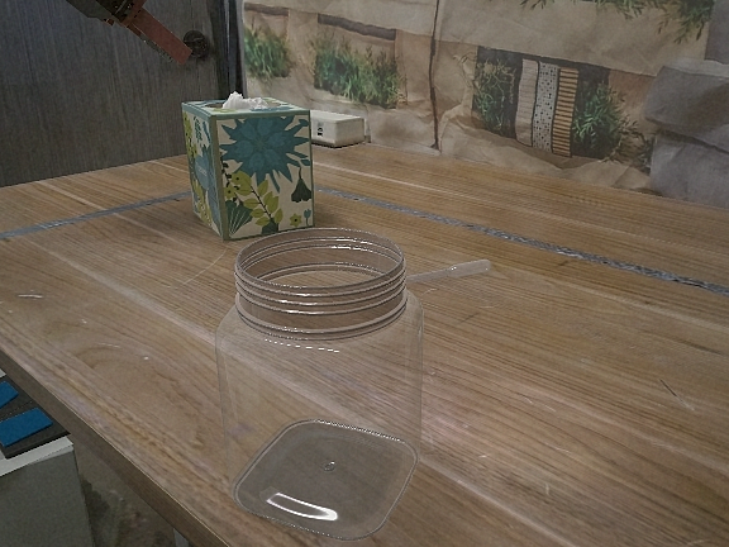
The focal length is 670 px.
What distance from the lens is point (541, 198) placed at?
2.834 feet

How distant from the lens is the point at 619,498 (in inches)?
13.59

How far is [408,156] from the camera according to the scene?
3.603 ft

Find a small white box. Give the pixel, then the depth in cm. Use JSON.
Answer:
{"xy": [323, 133], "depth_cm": 116.3}

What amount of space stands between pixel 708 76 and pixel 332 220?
47.1cm

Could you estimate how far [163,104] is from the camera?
2.463m

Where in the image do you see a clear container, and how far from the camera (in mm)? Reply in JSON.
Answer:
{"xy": [286, 326], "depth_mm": 291}

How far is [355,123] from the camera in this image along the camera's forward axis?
3.833 feet

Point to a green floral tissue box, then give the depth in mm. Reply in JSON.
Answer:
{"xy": [234, 180], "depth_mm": 697}

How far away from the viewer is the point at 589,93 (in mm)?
874

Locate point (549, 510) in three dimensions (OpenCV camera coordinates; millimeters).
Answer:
(94, 121, 337)

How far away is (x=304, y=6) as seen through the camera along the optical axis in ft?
3.973

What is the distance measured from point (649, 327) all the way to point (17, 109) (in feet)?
6.959

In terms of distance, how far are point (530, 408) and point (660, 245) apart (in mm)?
362

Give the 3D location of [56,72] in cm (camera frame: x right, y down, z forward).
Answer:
(-98.5, -64.2, 215.9)

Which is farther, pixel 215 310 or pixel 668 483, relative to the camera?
pixel 215 310

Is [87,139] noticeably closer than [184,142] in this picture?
Yes

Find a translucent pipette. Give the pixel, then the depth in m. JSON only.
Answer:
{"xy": [460, 267], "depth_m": 0.616}

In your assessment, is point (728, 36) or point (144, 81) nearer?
point (728, 36)

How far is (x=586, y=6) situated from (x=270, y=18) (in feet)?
2.078

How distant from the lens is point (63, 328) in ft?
1.751
